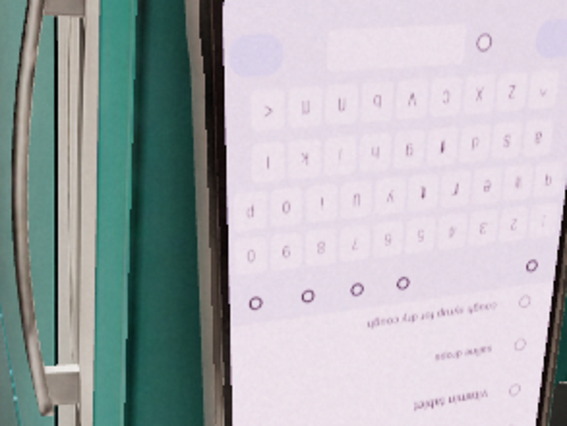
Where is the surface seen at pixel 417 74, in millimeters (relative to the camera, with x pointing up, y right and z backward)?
(24, 23, -155)

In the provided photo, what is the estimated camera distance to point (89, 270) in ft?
0.85

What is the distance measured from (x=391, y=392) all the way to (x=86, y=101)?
0.14 m

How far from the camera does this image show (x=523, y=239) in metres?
0.17

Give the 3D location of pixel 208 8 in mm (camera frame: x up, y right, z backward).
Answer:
(32, -12, -139)

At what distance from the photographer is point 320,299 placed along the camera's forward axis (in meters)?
0.16

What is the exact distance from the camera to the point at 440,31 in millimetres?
155

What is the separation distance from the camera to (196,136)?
0.493 ft

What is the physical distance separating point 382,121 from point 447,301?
0.131ft

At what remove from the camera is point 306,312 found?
0.16 m

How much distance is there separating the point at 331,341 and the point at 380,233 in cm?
2.3

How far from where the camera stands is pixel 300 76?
148 millimetres

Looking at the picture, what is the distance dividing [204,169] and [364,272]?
1.48 inches

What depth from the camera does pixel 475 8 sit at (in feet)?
0.51

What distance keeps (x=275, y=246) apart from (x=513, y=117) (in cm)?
5.1

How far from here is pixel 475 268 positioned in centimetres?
17.1

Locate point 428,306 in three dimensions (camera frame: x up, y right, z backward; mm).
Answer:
(-19, 29, -170)

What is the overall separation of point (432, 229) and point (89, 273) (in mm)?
131
